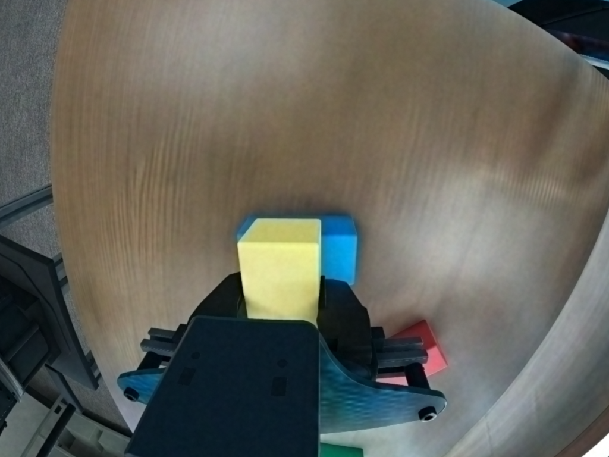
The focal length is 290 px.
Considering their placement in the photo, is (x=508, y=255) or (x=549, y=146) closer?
(x=549, y=146)

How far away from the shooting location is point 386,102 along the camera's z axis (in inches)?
5.57

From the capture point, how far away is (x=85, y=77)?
0.140 meters

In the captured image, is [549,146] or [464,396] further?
[464,396]

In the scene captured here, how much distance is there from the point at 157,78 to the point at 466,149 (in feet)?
0.619

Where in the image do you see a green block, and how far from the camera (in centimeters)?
[339,454], 25.9 centimeters

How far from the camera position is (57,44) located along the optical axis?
72.9 cm

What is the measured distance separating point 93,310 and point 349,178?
255 millimetres

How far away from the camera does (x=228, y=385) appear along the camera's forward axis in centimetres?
4.1

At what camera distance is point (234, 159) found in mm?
159

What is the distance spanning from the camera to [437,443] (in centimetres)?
27.4

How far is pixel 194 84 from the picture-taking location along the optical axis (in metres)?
0.143

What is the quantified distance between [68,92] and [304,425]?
0.239 meters

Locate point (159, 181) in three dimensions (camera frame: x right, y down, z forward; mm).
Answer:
(-92, -29, 166)

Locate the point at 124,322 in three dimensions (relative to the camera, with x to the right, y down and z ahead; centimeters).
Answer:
(-16.3, 8.4, 21.6)

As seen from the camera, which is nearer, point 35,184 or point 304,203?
point 304,203

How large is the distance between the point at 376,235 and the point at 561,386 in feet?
0.772

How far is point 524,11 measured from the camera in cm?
48.3
